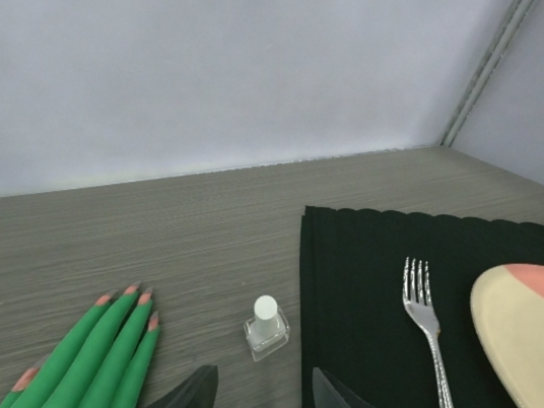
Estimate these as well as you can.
What depth would a depth sensor at the camera report for the white nail polish cap at (267, 325), in mm?

Estimated at 133 millimeters.

What depth would a depth sensor at the camera report for the clear nail polish bottle at (262, 345), in mm?

Estimated at 144 millimeters.

What depth would a depth sensor at the camera report for the spot at (443, 289), in mm?

Estimated at 203 millimeters.

What depth would a depth sensor at the camera report for the spot at (382, 275), in mm?

Estimated at 216 millimeters.

What depth would a depth sensor at the camera report for the spot at (492, 229), in mm?

Estimated at 268 millimeters.

What depth would a depth sensor at the camera report for the spot at (433, 217), in mm?

Estimated at 288 millimeters.

